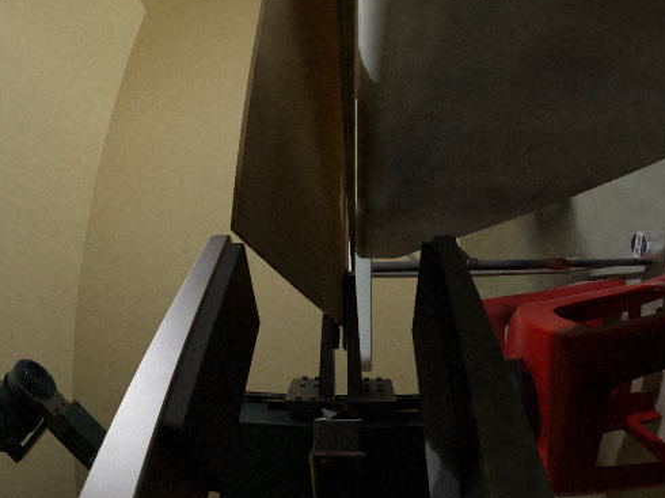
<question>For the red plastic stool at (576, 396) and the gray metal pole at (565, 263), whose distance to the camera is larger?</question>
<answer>the gray metal pole</answer>
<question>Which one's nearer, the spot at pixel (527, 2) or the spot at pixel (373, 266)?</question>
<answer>the spot at pixel (527, 2)</answer>
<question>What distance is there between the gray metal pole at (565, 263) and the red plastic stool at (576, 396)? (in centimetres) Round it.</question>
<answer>45 centimeters</answer>
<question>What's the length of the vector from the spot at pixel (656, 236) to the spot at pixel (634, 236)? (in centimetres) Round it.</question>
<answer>6 centimeters</answer>
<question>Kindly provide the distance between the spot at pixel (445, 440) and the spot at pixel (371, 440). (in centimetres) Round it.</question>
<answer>19 centimeters</answer>
